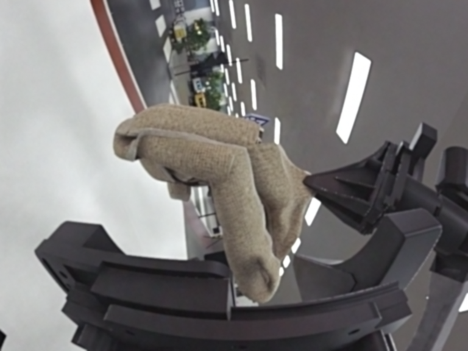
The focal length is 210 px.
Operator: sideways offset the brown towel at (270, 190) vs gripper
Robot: Right: 2.0 cm.
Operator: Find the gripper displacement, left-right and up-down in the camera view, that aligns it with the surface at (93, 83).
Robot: Left: 30.8 cm; up: 15.3 cm.
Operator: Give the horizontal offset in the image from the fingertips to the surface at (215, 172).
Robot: Left: 2.3 cm.
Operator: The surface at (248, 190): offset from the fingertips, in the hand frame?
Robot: Right: 0.0 cm; up: 5.3 cm; forward: 2.0 cm.
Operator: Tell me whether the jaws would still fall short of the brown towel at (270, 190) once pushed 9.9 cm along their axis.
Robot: No.
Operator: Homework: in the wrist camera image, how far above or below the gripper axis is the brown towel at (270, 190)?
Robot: Up: 3.7 cm.
